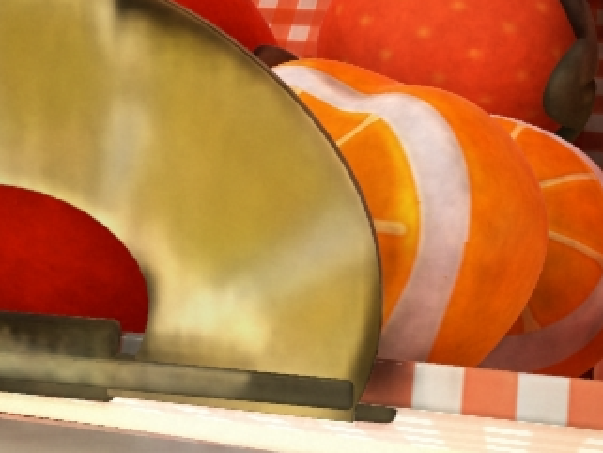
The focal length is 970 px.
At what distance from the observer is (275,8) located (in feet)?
0.838

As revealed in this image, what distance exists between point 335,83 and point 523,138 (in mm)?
45

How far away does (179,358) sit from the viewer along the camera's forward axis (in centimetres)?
10.0

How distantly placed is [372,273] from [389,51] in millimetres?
104

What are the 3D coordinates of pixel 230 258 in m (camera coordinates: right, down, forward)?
(-0.007, 0.003, 0.095)

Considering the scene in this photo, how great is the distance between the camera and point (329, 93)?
0.141 m

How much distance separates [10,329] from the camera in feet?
0.339

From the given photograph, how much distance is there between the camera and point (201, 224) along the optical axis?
0.095 metres

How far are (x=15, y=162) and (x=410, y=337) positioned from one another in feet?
0.180

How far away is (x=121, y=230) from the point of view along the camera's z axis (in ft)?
0.319

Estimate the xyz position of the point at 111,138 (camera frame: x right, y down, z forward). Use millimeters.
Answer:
(-18, -9, 95)

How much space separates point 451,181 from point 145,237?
0.139ft

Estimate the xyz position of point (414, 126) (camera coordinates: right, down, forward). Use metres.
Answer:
(0.014, -0.013, 0.125)

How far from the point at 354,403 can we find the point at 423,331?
0.030 m

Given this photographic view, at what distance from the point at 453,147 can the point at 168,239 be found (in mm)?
43

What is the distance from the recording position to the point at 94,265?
0.507ft

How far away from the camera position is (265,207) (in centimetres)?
9.3

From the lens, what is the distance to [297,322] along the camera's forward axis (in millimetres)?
96
